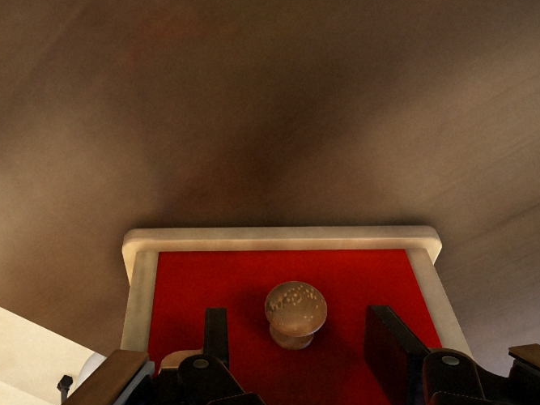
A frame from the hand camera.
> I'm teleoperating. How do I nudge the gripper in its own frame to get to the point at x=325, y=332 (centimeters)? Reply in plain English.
The point at x=325, y=332 is 1.5 centimetres right, 0.8 centimetres down and 1.4 centimetres forward.
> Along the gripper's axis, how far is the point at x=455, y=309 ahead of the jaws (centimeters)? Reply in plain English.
Approximately 9.2 centimetres.
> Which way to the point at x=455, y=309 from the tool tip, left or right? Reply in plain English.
Right for the point at x=455, y=309.
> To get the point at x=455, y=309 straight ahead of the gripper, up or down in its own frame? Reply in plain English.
To aim directly at the point at x=455, y=309, the end effector must shift, in its own frame, down.
